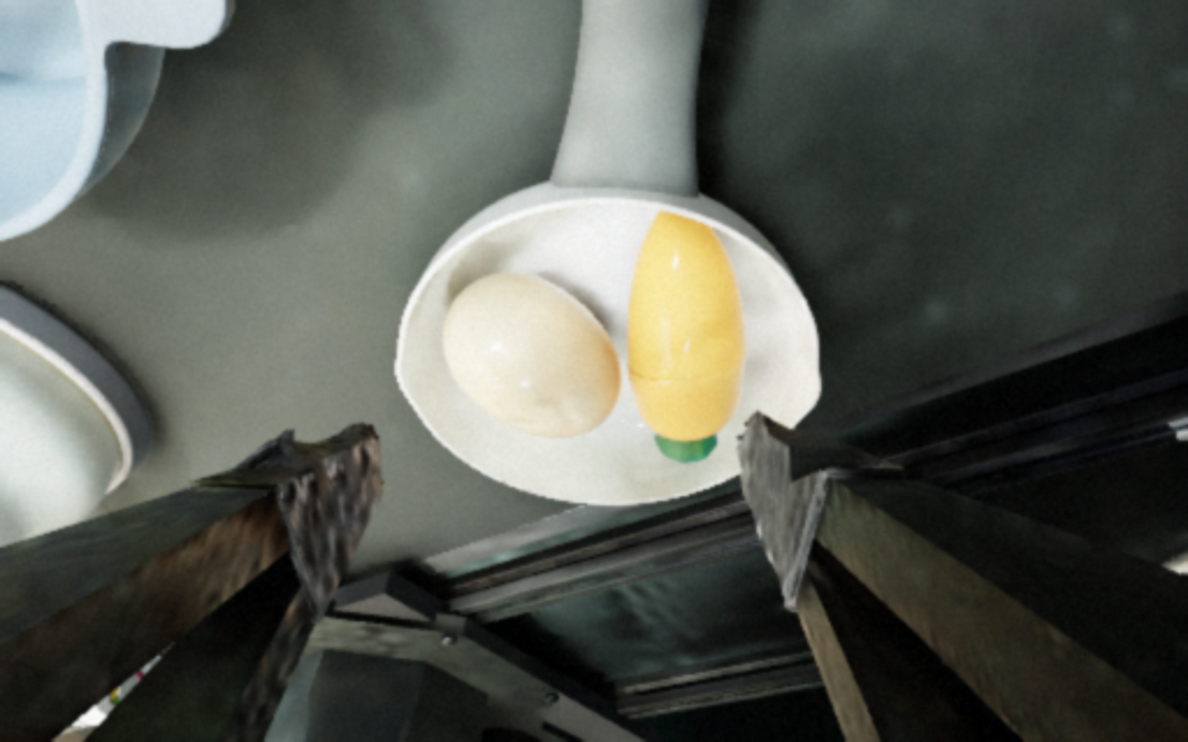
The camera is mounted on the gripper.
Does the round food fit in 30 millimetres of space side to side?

no

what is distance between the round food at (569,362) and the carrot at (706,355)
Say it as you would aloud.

thirty-seven millimetres

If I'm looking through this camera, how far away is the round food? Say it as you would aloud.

one hundred sixty-one millimetres

